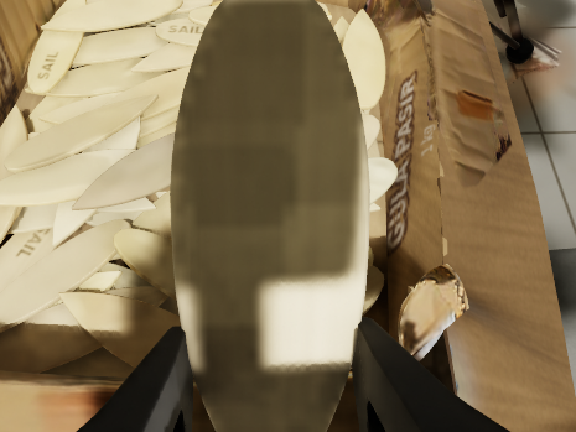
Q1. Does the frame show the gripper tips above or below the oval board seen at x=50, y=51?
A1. below

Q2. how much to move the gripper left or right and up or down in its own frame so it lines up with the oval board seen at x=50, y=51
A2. 15.0 cm left, 4.4 cm down

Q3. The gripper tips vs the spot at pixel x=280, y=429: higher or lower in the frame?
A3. higher

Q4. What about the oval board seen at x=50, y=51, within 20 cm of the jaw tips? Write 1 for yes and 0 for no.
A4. 0

